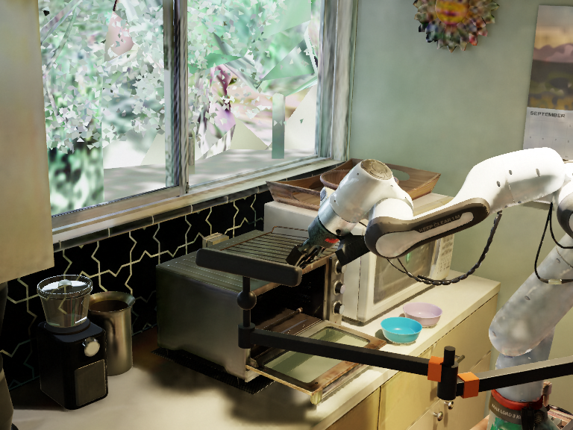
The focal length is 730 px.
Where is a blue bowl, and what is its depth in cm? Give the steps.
Position in the image: (403, 329)
Edges: (382, 328), (419, 332)
Span in the image = √((419 - 382)² + (332 - 328)²) = 37 px
True span ≈ 10.4 cm
Depth = focal length × true span / span in the image = 730 × 10.4 / 37 = 205.2 cm
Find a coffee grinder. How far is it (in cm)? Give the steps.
Position in the image: (61, 357)
Edges: (68, 274), (75, 409)
Span in the image = √((75 - 68)² + (409 - 274)²) = 135 px
True span ≈ 31.1 cm
Depth = focal length × true span / span in the image = 730 × 31.1 / 135 = 168.2 cm
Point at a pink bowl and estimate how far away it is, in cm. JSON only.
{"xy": [412, 312], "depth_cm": 222.7}
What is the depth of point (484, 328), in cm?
249.0
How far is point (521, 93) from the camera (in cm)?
235.2
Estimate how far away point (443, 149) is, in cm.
255.7
